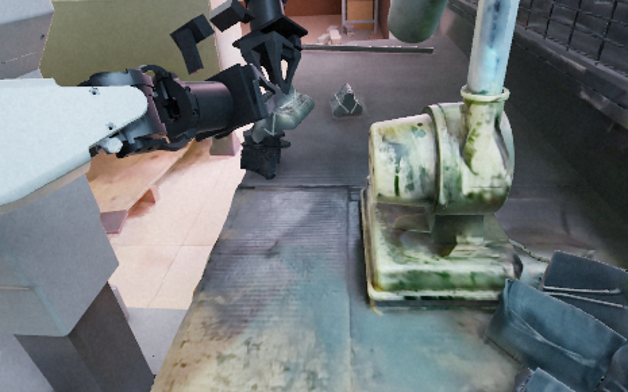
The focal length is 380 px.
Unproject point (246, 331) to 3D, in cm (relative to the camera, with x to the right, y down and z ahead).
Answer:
(-7.6, 15.3, 44.0)

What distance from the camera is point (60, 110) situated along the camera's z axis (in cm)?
28.2

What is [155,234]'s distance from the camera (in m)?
1.786

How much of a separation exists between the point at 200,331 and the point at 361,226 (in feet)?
0.872

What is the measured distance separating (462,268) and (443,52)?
3.758ft

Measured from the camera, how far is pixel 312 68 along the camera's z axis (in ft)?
4.186

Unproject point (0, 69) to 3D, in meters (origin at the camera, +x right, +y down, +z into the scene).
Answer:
(-0.398, -0.161, 0.469)

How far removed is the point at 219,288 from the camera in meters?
0.499

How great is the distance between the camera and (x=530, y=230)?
0.547m

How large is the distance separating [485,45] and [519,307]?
25.2 centimetres

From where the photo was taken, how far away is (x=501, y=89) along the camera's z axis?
0.331m

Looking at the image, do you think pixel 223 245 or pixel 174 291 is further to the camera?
pixel 174 291

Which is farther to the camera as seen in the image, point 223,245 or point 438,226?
point 223,245

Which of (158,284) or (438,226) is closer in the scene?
(438,226)

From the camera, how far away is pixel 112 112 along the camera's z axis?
0.300 m

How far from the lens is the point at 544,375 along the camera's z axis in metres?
0.311

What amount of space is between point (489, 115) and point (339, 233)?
0.964 ft
